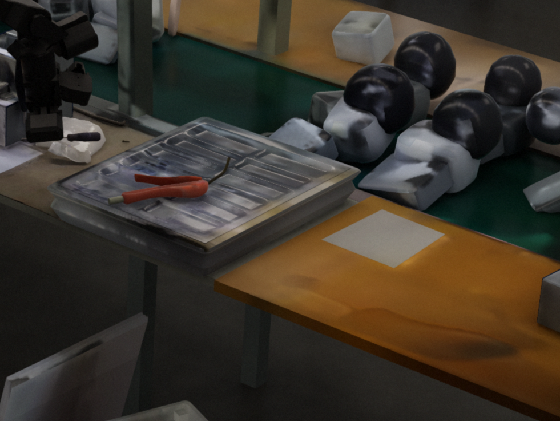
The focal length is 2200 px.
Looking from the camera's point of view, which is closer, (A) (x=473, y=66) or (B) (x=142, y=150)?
(B) (x=142, y=150)

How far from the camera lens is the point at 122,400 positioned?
391.0 centimetres

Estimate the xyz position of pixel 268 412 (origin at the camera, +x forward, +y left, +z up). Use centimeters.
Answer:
(463.4, 2.5, -42.5)

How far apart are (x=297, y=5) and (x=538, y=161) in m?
0.869

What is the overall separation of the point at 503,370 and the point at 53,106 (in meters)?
0.935

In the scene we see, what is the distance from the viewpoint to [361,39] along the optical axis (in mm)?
4360

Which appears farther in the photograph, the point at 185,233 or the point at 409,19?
the point at 409,19

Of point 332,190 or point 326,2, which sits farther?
point 326,2

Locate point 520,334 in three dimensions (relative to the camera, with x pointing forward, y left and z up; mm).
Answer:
(3383, -371, -190)

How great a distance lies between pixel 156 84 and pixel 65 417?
2.519ft

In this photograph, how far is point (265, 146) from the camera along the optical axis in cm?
383.4

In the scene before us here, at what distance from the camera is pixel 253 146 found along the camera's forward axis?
384.1cm

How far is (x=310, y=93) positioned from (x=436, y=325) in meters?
0.971

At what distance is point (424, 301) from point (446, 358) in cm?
18.6

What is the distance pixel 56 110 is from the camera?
12.156 ft

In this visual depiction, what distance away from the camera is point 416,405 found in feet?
15.423

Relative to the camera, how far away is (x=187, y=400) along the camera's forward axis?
15.288 ft

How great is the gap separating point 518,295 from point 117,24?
3.207 feet

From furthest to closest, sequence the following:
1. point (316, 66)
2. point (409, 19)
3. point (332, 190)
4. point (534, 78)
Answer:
1. point (409, 19)
2. point (316, 66)
3. point (534, 78)
4. point (332, 190)

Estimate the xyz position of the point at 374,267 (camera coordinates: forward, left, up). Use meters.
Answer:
(3.562, -0.153, -0.092)

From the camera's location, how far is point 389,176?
3838 mm

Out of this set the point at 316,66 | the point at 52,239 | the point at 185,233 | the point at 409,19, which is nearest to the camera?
the point at 185,233

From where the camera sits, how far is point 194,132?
387.5 cm
